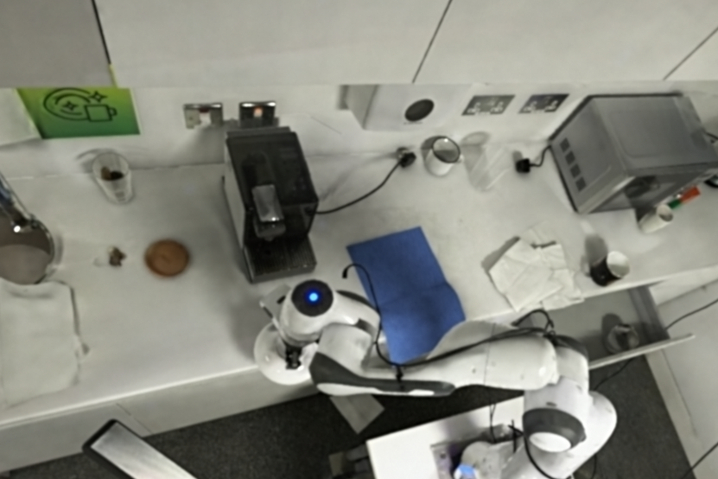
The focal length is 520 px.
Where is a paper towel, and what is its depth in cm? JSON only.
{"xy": [38, 371], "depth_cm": 112.2}
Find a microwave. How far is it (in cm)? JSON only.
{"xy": [616, 156], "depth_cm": 156.5}
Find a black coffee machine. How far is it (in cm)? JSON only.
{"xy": [287, 189], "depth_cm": 118.6}
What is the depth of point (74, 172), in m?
1.282
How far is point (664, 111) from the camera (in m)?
1.706
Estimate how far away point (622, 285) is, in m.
1.736
